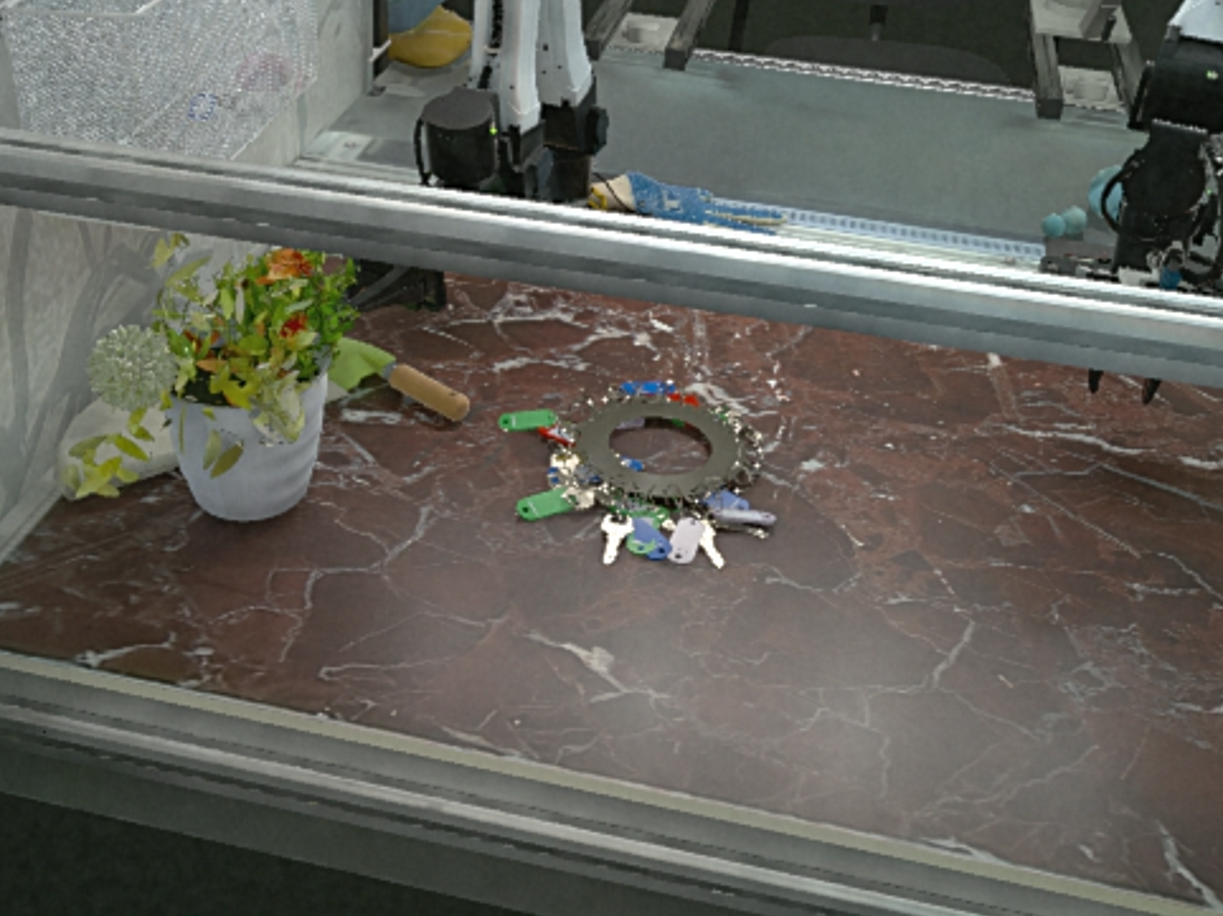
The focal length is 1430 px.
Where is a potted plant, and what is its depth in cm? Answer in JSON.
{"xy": [222, 422], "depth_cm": 101.0}
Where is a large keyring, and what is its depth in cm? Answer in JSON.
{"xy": [587, 435], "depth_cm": 118.3}
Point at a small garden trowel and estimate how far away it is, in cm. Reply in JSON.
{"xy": [374, 361], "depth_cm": 124.6}
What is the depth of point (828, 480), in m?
1.162
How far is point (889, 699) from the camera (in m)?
0.957
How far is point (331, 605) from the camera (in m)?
1.007
